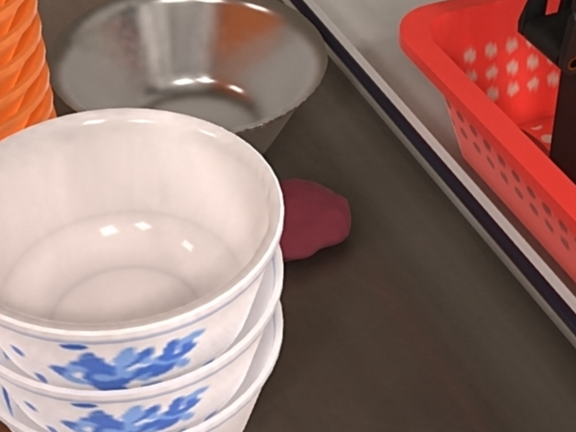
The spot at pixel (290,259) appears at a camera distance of 49.8 cm.
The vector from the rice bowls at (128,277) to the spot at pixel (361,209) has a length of 16.2 cm.
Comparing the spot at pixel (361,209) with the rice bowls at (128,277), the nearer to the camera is the rice bowls at (128,277).
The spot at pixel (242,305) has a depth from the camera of 34.6 cm.
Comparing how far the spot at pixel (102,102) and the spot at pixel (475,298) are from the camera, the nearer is the spot at pixel (475,298).
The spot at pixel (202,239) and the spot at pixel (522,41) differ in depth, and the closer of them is the spot at pixel (202,239).
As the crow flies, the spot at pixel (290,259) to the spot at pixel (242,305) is 15.2 cm.
